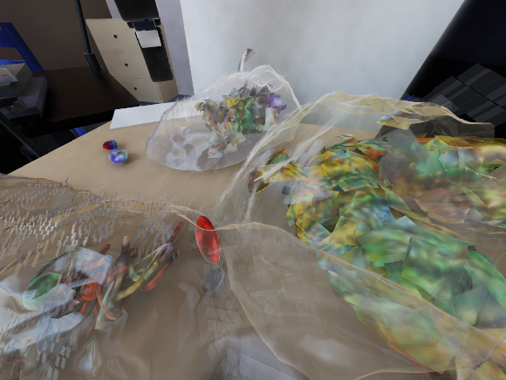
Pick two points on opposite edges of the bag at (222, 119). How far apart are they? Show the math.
Physical size: about 18.2 cm
Edge pixels: (159, 164), (287, 74)
Size in pixels = sqrt((287 - 159)^2 + (164 - 74)^2) = 156 px
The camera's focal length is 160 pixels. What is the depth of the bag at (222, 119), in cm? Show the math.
Distance = focal length * physical size / size in pixels = 160 * 18.2 / 156 = 18.7 cm
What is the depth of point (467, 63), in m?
0.133
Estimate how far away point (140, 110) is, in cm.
32.1
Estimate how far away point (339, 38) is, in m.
0.263
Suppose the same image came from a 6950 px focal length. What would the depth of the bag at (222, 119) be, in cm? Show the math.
Distance = focal length * physical size / size in pixels = 6950 * 18.2 / 156 = 810.8 cm
